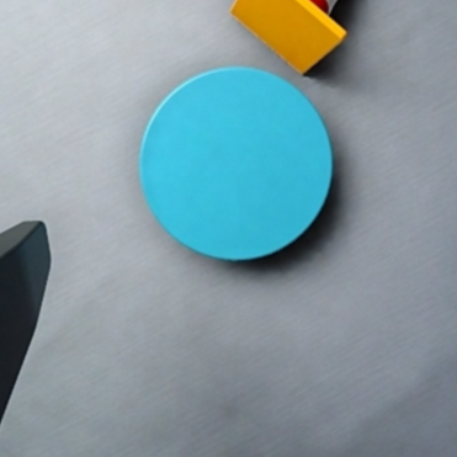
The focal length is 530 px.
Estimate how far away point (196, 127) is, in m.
0.138
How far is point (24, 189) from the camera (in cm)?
15.2
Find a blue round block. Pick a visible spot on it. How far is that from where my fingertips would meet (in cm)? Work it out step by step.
Where the fingertips would meet: at (256, 236), depth ≈ 10.9 cm
Blue round block: at (235, 139), depth ≈ 13.9 cm
Forward = object depth − fingertip depth = 13.9 − 10.9 = 3.0 cm
Right of the fingertips ≈ -0.3 cm
Down from the fingertips ≈ -2.1 cm
Distance = √(forward² + right² + down²) = √(3.0² + (-0.3)² + (-2.1)²) = 3.7 cm
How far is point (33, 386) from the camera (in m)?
0.155
